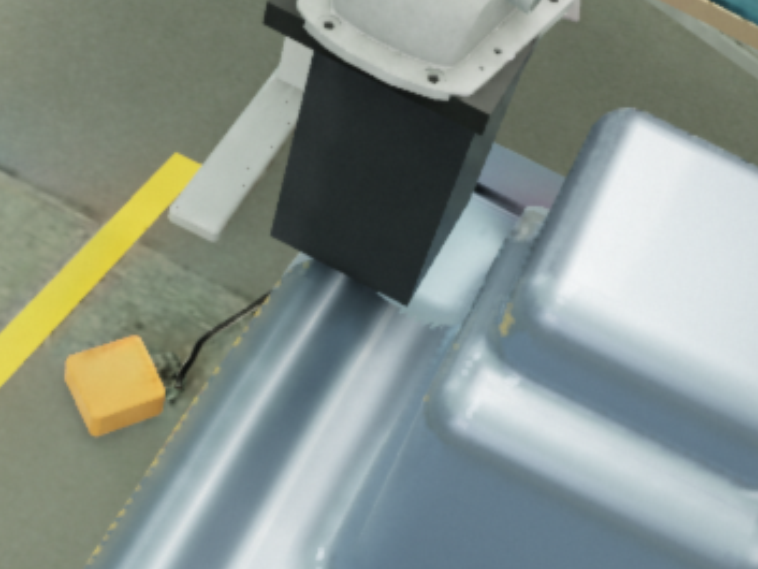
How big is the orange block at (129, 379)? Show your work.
Physical span ≈ 11.8 cm
Edge pixels: (75, 399), (180, 361)
Span in the image = √((180 - 75)² + (399 - 361)²) = 112 px
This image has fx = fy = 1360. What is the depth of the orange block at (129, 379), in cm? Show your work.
Distance from the camera = focal length · physical span / span in the image = 1360 · 11.8 / 112 = 143.3 cm
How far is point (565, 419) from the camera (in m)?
0.854
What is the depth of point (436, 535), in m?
0.934
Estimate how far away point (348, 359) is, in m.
1.190
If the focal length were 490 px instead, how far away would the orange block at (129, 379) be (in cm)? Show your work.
Distance from the camera = focal length · physical span / span in the image = 490 · 11.8 / 112 = 51.6 cm
